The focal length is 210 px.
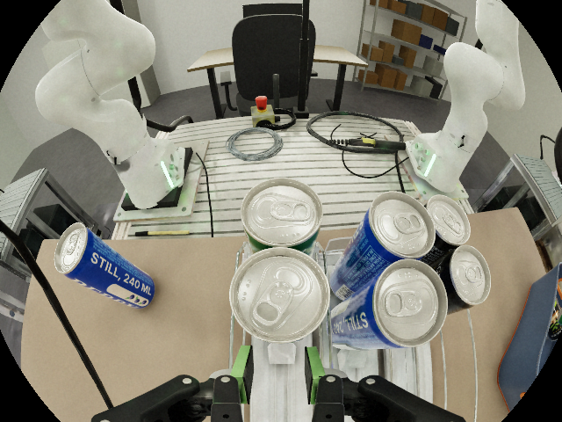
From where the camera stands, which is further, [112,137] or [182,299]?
[112,137]

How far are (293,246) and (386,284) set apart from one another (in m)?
0.058

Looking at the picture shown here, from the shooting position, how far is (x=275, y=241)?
121 mm

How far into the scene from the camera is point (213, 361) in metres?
0.184

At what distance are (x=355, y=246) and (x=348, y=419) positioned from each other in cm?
19.5

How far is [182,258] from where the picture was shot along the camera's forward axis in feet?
0.845

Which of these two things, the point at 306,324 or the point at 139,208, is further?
the point at 139,208

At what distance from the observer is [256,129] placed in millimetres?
629

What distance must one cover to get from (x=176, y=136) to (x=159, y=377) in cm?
71.1

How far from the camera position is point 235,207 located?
1.557 feet

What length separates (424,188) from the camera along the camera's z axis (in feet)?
1.632

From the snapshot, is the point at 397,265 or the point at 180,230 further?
the point at 180,230

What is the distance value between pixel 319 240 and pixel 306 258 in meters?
0.166

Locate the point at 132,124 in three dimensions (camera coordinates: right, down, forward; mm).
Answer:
(-288, -167, 311)

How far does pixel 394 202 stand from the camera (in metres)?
0.134

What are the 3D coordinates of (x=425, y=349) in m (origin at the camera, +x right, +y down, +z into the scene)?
(0.174, 0.166, 0.171)

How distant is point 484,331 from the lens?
0.562 feet
